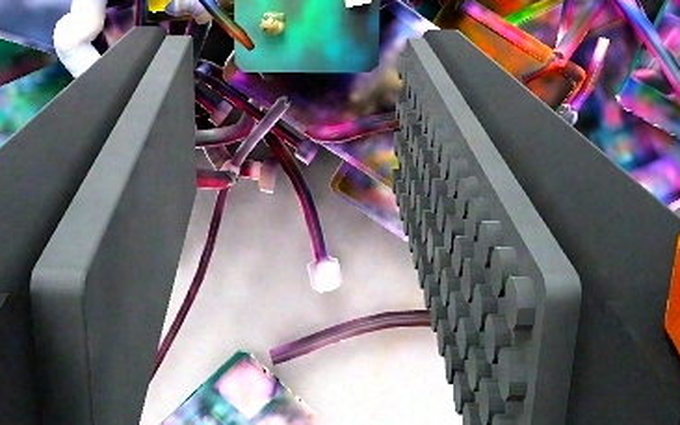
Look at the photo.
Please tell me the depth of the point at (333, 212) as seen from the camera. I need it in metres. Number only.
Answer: 0.139
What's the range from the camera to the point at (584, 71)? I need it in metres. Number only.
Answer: 0.122
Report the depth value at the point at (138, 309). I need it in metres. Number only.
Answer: 0.069
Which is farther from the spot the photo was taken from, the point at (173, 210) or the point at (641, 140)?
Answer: point at (641, 140)
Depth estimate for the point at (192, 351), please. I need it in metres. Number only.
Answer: 0.144
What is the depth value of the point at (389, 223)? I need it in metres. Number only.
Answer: 0.131
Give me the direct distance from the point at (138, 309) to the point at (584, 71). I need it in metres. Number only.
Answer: 0.075
